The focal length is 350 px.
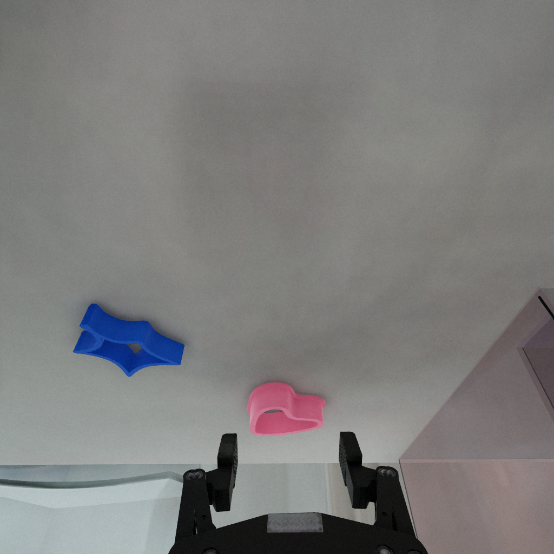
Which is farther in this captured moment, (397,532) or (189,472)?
(189,472)

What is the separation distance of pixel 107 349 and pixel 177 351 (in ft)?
0.105

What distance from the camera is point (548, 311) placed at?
13.4 cm

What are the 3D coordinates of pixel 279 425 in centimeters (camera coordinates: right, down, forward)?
(0.2, 9.9, 23.1)

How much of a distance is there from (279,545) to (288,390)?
90mm

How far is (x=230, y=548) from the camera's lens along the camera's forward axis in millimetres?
121

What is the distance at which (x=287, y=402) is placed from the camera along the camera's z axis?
0.202 m

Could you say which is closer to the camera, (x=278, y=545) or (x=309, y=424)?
(x=278, y=545)

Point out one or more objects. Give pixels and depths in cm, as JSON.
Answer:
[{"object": "pink cookie cutter", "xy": [283, 399], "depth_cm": 20.1}, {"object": "blue cutter", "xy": [100, 332], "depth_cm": 14.9}]

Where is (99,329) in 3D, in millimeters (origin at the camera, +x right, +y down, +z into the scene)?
(-76, 23, 149)

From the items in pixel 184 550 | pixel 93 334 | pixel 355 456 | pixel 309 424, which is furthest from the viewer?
pixel 309 424

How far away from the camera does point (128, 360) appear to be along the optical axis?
0.570 ft

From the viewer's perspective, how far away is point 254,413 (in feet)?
0.673

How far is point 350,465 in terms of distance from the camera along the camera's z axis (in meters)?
0.167

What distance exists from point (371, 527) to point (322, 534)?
0.061ft

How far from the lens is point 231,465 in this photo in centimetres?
16.7

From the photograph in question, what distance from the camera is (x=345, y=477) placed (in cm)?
17.1
